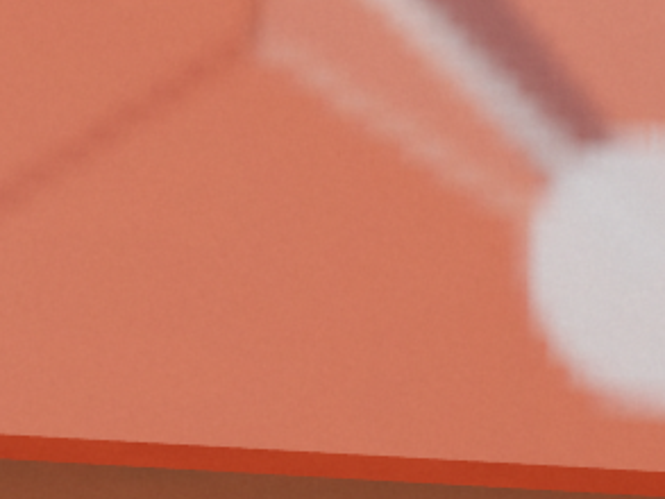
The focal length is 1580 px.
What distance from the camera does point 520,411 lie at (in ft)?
0.199

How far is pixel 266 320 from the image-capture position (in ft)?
0.201

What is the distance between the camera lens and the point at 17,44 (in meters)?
0.064

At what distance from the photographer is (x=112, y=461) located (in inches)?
2.36

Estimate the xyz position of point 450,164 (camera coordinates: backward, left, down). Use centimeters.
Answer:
(-6.4, -0.5, -0.3)

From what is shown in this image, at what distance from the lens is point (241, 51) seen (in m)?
0.065

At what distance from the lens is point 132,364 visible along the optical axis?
0.060 meters

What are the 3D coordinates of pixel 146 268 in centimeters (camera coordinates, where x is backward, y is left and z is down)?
(-6.2, 0.7, 0.1)

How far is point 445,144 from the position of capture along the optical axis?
0.064 m

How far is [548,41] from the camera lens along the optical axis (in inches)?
2.58

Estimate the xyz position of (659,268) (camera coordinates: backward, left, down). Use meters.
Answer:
(-0.063, -0.013, 0.001)

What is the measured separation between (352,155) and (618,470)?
0.053 ft

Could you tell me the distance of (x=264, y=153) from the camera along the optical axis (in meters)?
0.063
